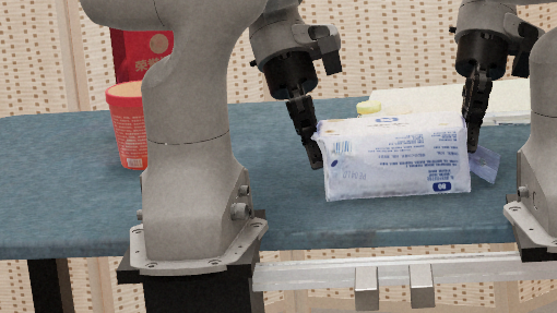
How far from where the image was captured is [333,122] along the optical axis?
74.13 inches

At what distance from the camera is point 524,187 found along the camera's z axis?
1.655m

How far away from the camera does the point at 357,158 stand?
180.6 cm

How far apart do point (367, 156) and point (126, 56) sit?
1.935 ft

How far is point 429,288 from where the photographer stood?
1604 mm

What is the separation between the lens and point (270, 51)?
6.203 ft

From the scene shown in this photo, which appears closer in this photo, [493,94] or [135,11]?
[135,11]

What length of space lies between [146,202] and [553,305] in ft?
5.980

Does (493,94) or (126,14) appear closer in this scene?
(126,14)

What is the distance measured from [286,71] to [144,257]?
40.0cm

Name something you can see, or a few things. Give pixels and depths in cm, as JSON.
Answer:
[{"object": "tissue pack", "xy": [413, 170], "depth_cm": 181.5}]

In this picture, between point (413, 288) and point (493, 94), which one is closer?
point (413, 288)

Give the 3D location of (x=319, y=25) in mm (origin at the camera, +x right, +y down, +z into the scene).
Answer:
(61, -194, 1902)

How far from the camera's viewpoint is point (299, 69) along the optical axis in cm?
188.3

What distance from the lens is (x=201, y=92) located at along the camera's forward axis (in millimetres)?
1627

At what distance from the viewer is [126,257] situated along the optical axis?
1645 millimetres

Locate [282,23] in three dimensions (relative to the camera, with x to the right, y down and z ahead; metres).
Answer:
(0.006, -0.197, 1.899)

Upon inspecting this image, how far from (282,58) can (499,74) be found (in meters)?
0.322
